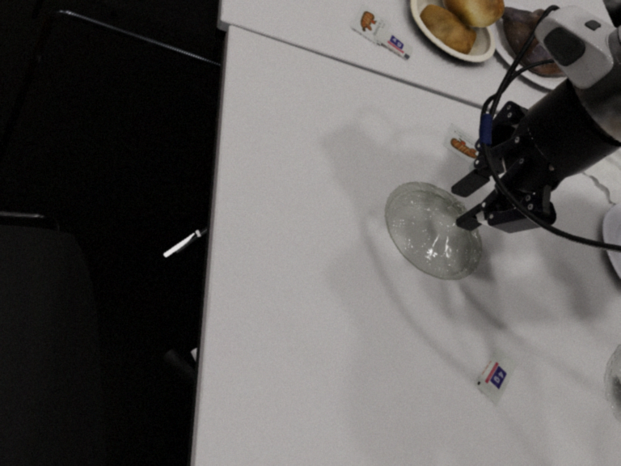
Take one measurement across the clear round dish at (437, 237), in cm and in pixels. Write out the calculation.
Real size ~ 12.1 cm
Opposite edges: (404, 183), (463, 279)
Size in pixels = sqrt((463 - 404)**2 + (279 - 183)**2) = 113 px
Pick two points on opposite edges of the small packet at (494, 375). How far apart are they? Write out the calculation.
Real size ~ 3.0 cm
Opposite edges: (483, 368), (507, 383)
Size in pixels = sqrt((507 - 483)**2 + (383 - 368)**2) = 28 px
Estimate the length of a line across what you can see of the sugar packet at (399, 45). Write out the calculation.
Real size ~ 5.6 cm
Opposite edges: (377, 31), (411, 54)
Size in pixels = sqrt((411 - 377)**2 + (54 - 31)**2) = 41 px
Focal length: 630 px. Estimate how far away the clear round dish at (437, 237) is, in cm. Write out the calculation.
Depth = focal length * real size / size in pixels = 630 * 12.1 / 113 = 67.5 cm
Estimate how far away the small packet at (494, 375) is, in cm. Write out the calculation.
Depth = focal length * real size / size in pixels = 630 * 3.0 / 28 = 67.5 cm
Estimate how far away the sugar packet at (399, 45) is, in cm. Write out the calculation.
Depth = focal length * real size / size in pixels = 630 * 5.6 / 41 = 86.0 cm
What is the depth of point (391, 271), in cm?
63.6
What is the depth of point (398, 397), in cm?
56.3
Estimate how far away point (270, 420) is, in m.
0.502
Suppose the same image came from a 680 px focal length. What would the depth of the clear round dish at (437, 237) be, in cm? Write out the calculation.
Depth = focal length * real size / size in pixels = 680 * 12.1 / 113 = 72.8 cm
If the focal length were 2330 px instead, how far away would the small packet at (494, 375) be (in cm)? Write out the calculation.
Depth = focal length * real size / size in pixels = 2330 * 3.0 / 28 = 249.6 cm
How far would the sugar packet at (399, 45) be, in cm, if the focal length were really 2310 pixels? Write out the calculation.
Depth = focal length * real size / size in pixels = 2310 * 5.6 / 41 = 315.5 cm
